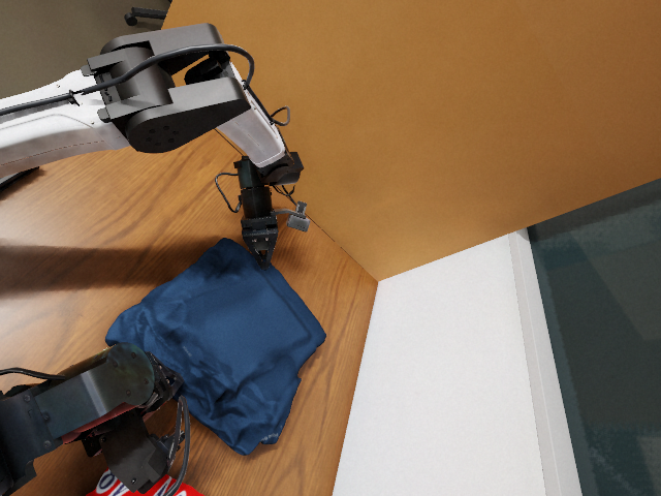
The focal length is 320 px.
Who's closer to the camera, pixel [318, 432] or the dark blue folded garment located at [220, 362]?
the dark blue folded garment located at [220, 362]

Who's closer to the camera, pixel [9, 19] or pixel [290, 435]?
pixel [290, 435]

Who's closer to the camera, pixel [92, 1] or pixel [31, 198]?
pixel [31, 198]

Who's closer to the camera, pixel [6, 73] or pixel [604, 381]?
pixel [604, 381]

